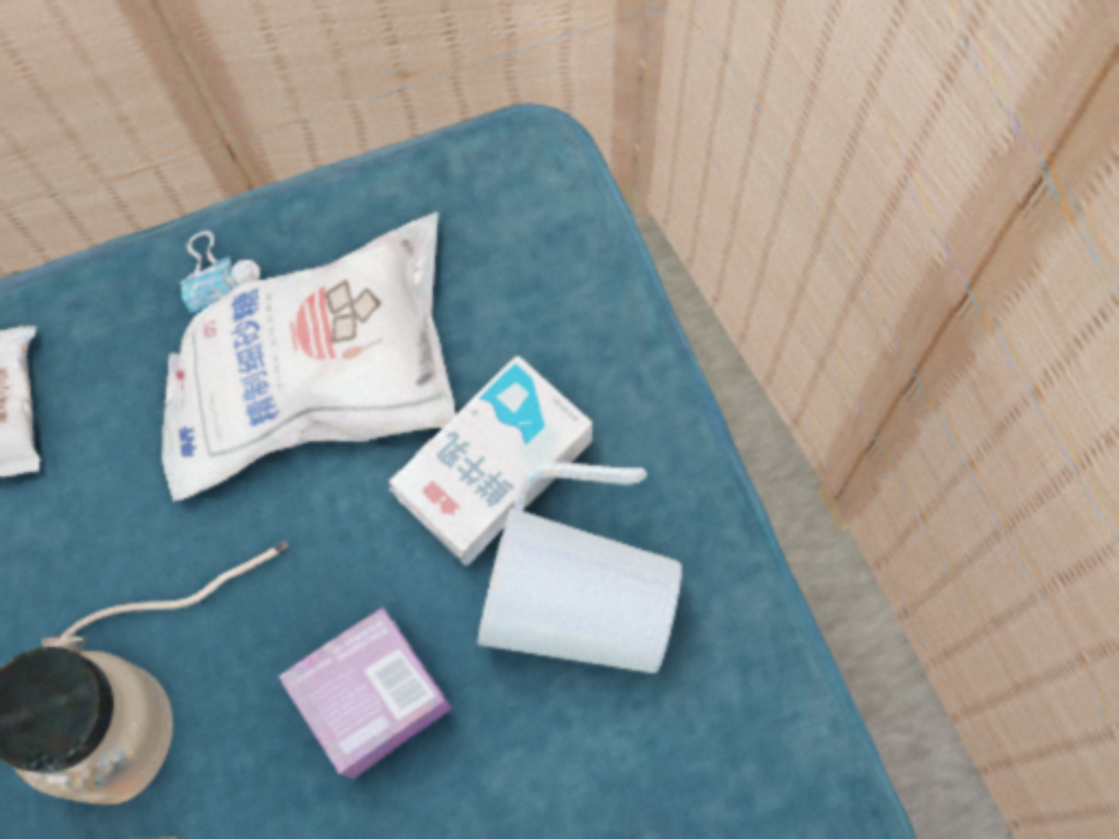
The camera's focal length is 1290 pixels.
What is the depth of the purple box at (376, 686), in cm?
70.5
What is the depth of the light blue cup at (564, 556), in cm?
73.2
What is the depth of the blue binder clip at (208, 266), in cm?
84.2
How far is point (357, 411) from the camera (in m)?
0.789
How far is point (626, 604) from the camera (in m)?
0.710
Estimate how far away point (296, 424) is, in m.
0.795
